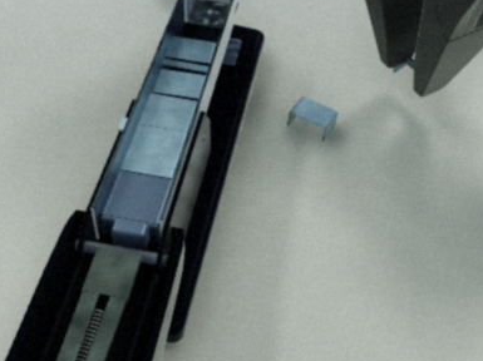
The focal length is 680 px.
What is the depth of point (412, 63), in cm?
22.2
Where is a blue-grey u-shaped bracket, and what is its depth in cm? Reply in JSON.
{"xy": [318, 115], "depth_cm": 20.9}
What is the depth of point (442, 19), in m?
0.174
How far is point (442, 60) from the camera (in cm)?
19.1
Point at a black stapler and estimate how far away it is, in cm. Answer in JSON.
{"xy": [117, 300], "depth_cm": 13.8}
